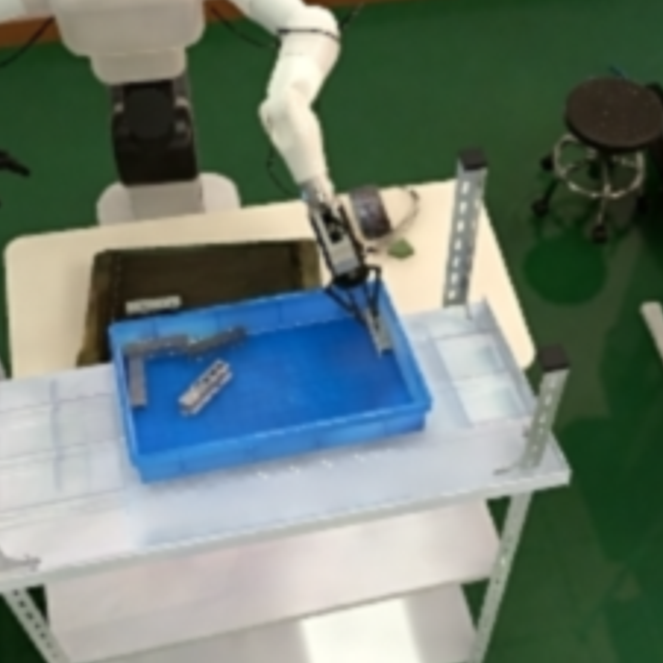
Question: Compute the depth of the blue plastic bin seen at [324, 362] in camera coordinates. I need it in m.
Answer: 2.12

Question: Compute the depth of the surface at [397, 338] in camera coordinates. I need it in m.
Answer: 2.10

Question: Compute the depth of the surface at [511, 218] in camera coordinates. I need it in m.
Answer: 3.79

